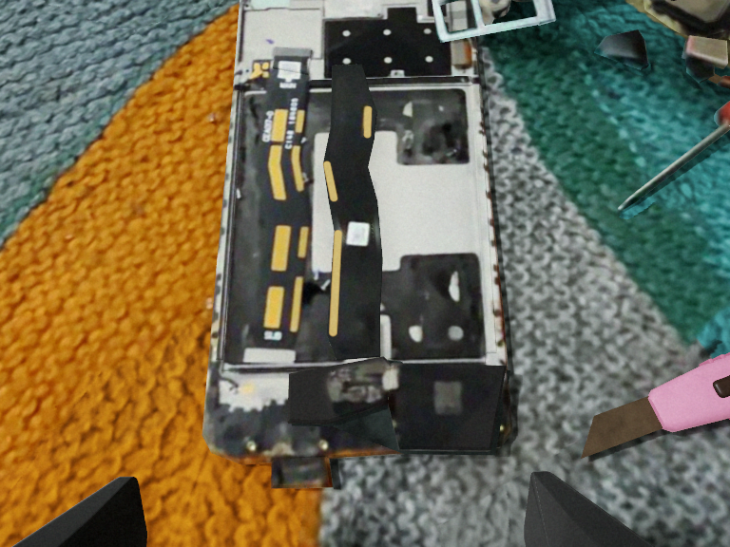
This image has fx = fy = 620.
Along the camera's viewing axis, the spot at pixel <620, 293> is 15.4 cm out.
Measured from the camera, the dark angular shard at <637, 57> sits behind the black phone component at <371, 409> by 3.8 cm.
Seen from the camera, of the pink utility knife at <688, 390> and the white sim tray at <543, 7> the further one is the white sim tray.
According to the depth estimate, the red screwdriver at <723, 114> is 16.5 cm from the camera.
